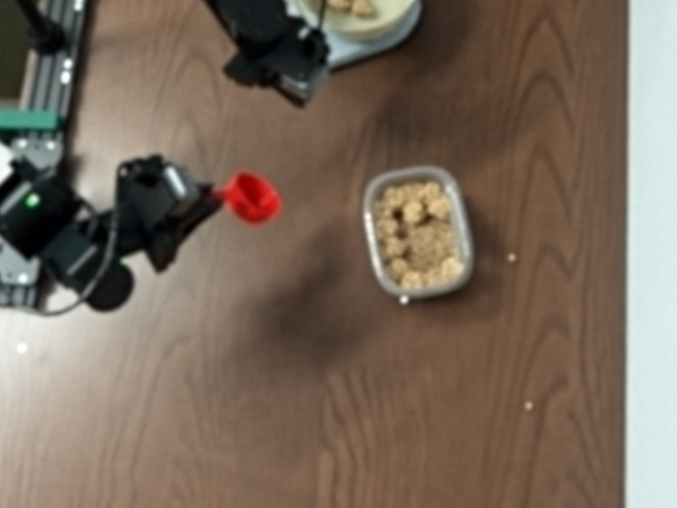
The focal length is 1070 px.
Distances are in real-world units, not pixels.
The spot at 55,74 and the spot at 86,78 are 0.04 m apart.
The real-world distance between the spot at 12,321 and the spot at 163,124 is approximately 0.33 m.
In the real scene, the spot at 570,240 and the spot at 39,285 are separated by 0.68 m, point to point.
From where the picture was taken, the spot at 570,240 is about 1.36 m away.
Looking through the camera, the spot at 86,78 is about 1.47 m away.
